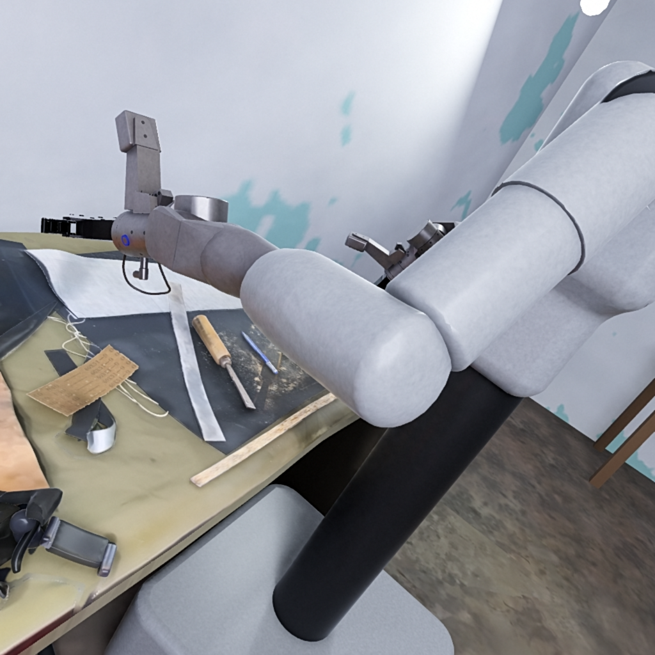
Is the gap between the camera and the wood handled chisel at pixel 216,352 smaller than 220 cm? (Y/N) Y
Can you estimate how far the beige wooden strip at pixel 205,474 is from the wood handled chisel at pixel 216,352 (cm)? 31.0 cm
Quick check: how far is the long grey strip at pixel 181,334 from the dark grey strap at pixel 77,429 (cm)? 36.8 cm
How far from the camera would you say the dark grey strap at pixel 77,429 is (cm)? 72.3 cm
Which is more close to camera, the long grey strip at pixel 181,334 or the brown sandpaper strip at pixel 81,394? the brown sandpaper strip
